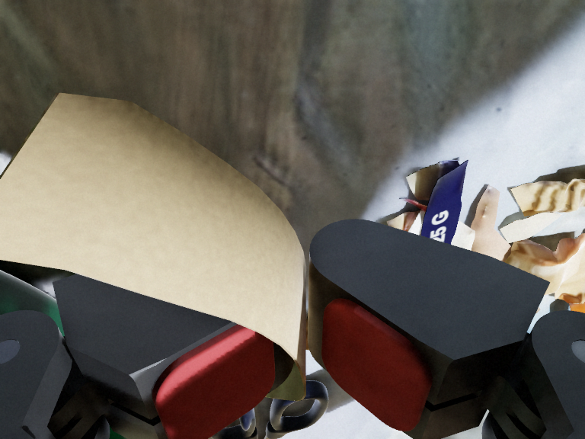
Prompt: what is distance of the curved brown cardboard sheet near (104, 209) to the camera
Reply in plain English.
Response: The camera is separated from the curved brown cardboard sheet near (104, 209) by 2 inches.

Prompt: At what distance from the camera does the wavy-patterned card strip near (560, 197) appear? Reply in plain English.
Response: Measured from the camera, the wavy-patterned card strip near (560, 197) is 9 inches away.

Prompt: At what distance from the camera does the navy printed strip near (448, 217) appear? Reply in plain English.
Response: The depth of the navy printed strip near (448, 217) is 9 inches.

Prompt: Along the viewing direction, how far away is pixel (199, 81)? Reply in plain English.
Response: Seen from the camera, pixel (199, 81) lies at a depth of 6 inches.

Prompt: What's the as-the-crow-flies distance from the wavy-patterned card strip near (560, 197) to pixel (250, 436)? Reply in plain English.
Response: In the real scene, the wavy-patterned card strip near (560, 197) and pixel (250, 436) are separated by 11 inches, point to point.

